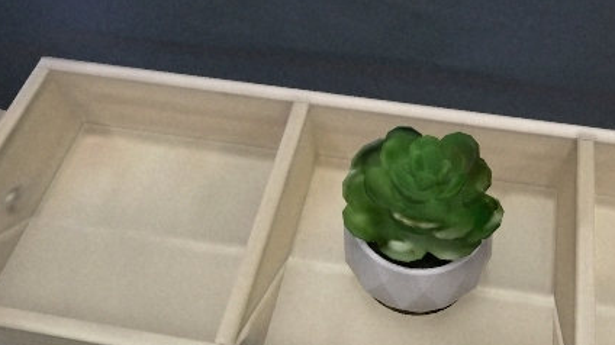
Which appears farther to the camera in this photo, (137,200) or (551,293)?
(137,200)

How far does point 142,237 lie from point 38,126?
0.241ft

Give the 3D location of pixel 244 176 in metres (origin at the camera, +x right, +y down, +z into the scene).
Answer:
(-0.031, 0.002, 0.331)

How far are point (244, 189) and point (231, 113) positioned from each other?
0.038 meters

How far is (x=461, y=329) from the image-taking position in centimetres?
27.3

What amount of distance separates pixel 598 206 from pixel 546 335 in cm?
7.4

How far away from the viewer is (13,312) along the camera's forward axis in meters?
0.256

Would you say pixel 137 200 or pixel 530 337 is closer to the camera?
pixel 530 337

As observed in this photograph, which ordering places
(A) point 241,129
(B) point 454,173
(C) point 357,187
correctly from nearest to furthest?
(B) point 454,173
(C) point 357,187
(A) point 241,129

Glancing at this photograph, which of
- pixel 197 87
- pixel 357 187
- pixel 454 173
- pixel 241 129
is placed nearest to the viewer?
pixel 454 173

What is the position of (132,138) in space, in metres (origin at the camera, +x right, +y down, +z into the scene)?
(-0.091, -0.018, 0.353)

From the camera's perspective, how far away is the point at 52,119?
336mm

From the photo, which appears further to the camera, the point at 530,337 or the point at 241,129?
the point at 241,129

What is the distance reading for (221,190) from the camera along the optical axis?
32.8 centimetres

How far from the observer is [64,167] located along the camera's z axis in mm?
347

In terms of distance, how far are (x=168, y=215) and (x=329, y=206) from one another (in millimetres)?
79

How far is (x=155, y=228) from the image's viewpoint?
320 millimetres

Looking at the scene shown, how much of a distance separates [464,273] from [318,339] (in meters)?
0.074

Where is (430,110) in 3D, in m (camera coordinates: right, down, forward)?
(0.056, -0.028, 0.288)

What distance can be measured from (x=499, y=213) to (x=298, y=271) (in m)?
0.106

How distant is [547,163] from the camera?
0.291 meters

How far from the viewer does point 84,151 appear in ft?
1.153

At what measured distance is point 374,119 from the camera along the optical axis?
29.6 cm
